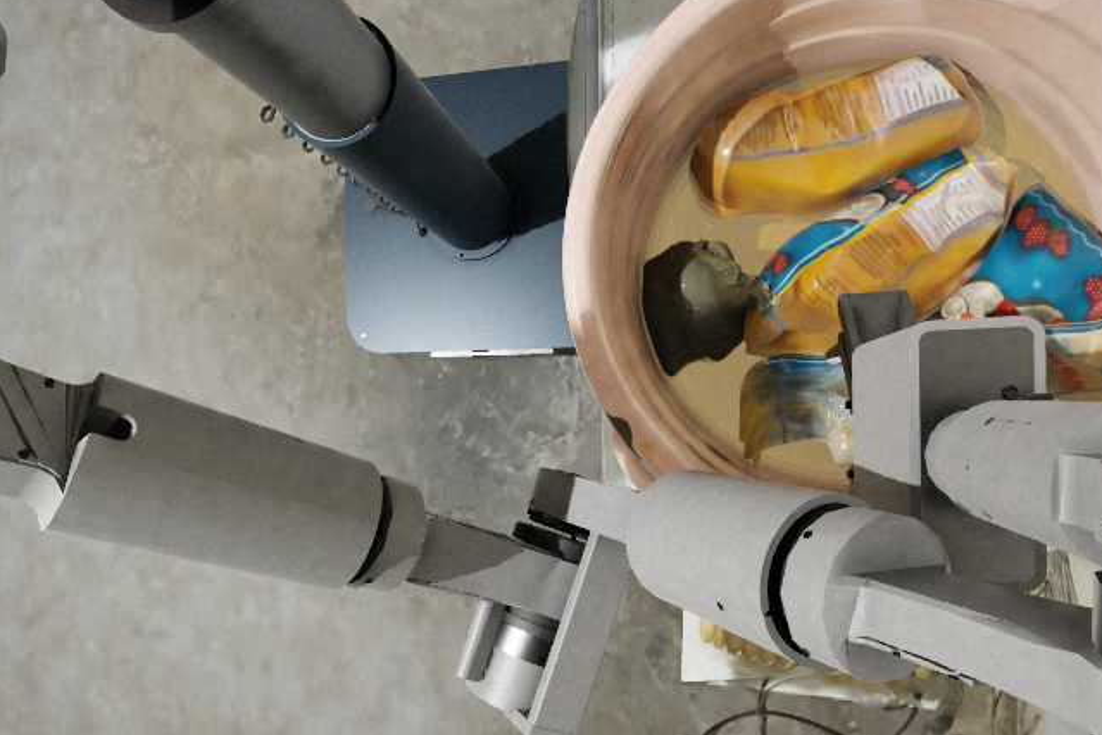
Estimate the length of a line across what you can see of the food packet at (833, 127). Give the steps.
Real size ≈ 8.7 cm
Opposite edges: (822, 83), (851, 198)
Apparent size = √((851 - 822)² + (198 - 83)²) = 119 px
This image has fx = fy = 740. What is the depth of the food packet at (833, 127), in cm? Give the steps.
Depth = focal length · real size / apparent size = 740 · 8.7 / 119 = 54.1 cm
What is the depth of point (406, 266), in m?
1.45
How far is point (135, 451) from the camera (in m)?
0.25
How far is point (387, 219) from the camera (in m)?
1.45
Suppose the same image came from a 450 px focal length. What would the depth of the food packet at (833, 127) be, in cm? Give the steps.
Depth = focal length · real size / apparent size = 450 · 8.7 / 119 = 32.9 cm
